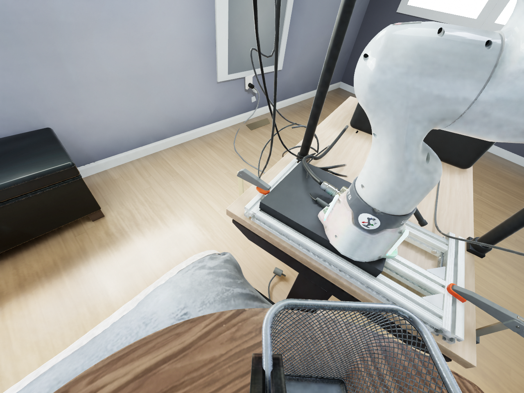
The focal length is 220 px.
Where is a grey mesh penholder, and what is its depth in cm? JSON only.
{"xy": [328, 385], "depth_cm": 19.1}
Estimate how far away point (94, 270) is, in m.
1.172
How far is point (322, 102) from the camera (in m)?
0.631
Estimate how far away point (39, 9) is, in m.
1.043
